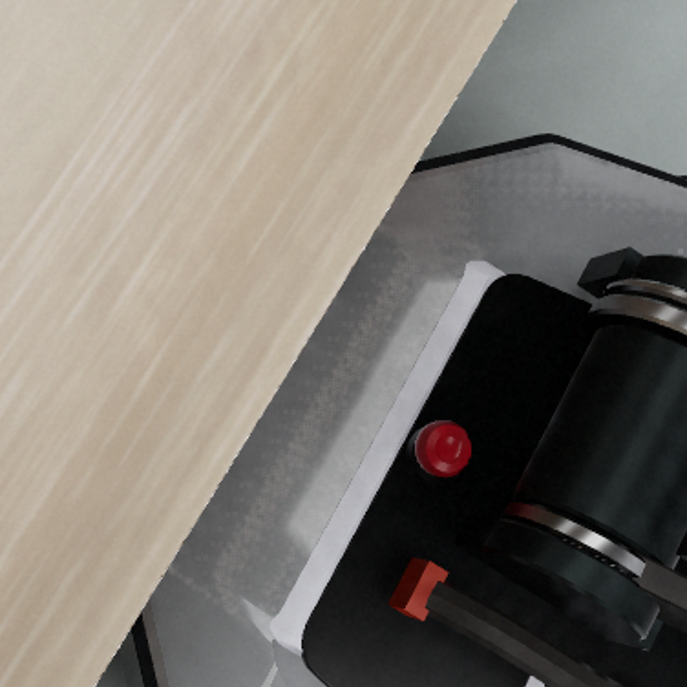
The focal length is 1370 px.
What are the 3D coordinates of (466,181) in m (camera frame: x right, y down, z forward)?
(0.072, -0.095, 0.807)

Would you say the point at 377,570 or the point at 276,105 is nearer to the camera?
the point at 276,105

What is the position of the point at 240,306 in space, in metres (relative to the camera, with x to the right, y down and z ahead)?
(-0.017, -0.006, 0.232)

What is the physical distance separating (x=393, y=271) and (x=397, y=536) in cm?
14.6

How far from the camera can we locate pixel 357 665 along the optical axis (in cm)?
73.4

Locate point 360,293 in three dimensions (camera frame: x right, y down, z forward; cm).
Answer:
(1.0, -2.8, 77.1)

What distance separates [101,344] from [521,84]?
87.1cm

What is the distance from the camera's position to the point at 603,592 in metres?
0.675

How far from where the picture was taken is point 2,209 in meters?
0.221

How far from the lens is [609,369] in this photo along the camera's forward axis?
0.716 m

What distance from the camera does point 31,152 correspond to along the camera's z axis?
0.223 m

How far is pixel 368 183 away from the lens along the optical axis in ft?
0.790

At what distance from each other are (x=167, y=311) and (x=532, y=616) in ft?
1.884

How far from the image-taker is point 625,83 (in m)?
1.081

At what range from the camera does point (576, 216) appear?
0.813 metres

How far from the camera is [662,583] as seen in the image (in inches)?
26.91

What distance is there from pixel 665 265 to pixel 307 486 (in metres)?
0.223

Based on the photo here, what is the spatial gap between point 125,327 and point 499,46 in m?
0.869

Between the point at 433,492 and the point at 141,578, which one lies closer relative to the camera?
the point at 141,578

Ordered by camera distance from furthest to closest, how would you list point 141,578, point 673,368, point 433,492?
point 433,492, point 673,368, point 141,578

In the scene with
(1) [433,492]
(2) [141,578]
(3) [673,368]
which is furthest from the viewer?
(1) [433,492]

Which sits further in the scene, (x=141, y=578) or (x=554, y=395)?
(x=554, y=395)

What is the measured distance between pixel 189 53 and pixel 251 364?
0.178 ft
